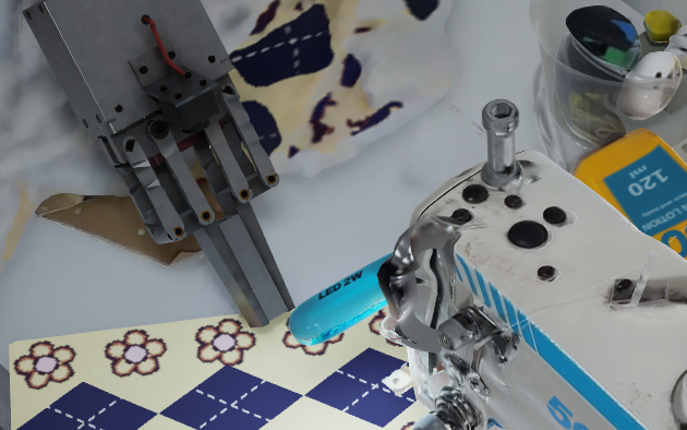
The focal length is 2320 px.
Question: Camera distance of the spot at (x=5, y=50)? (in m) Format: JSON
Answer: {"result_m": 1.44}

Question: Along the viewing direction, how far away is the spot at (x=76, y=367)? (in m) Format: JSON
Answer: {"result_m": 1.30}

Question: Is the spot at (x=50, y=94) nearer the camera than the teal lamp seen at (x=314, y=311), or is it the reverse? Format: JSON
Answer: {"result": "teal lamp seen at (x=314, y=311)"}

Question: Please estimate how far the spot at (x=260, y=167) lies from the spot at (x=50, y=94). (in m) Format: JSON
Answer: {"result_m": 0.18}

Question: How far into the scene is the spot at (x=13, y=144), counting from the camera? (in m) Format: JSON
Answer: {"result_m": 1.37}

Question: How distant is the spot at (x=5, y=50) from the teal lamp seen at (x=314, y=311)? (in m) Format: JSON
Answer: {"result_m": 0.39}

